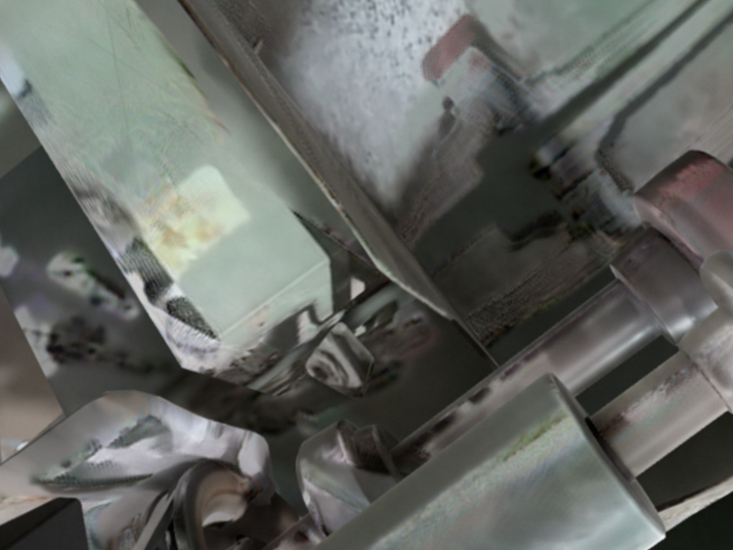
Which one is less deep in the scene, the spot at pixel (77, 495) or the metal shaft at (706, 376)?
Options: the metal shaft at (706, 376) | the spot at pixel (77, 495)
the metal shaft at (706, 376)
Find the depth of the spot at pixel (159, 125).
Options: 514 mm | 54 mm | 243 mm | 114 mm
514 mm
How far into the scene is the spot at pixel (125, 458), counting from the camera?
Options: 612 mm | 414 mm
414 mm
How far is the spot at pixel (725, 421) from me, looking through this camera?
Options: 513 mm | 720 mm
513 mm
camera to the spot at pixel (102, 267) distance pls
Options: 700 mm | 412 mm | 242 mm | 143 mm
700 mm
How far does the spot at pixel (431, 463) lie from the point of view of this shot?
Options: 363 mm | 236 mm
236 mm
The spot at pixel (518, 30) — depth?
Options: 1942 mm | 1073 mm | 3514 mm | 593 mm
593 mm
